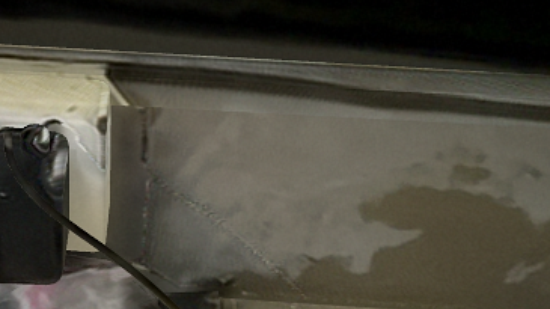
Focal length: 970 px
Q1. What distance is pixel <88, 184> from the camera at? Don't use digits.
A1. Forty-six centimetres

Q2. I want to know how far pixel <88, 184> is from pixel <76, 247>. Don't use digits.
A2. Five centimetres

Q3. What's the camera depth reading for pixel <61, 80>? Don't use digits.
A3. Forty-four centimetres

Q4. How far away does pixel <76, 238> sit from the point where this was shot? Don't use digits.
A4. Forty-nine centimetres

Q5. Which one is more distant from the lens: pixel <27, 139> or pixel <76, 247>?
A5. Pixel <76, 247>

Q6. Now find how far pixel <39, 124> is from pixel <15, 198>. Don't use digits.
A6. Four centimetres

